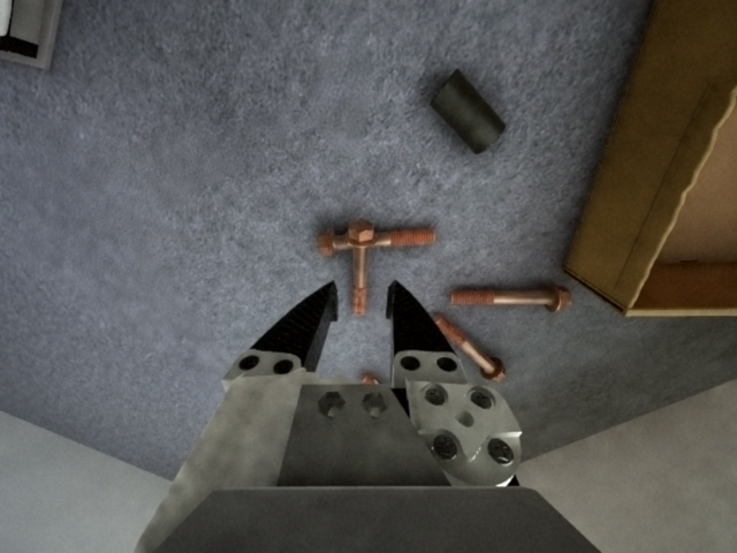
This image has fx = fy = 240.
Pick the farther one: the point at (235, 237) or the dark sleeve located at (451, 98). Answer: the point at (235, 237)
Pick the farther one: the copper bolt located at (356, 237) or the point at (70, 507). Answer: the point at (70, 507)
Pick the farther one: the point at (548, 308) or the point at (371, 226). Answer: the point at (548, 308)
Pick the farther one: the point at (5, 373) or the point at (241, 103). Answer: the point at (5, 373)
How far into the scene is the point at (569, 386), counting from the camera? Answer: 8.3 in
Calculate the distance from the point at (70, 507) to the point at (241, 103). Answer: 19.3 in
If you measured straight from the copper bolt located at (356, 237) to the dark sleeve located at (451, 98) with a ruler, what would you get? Answer: 3.1 in
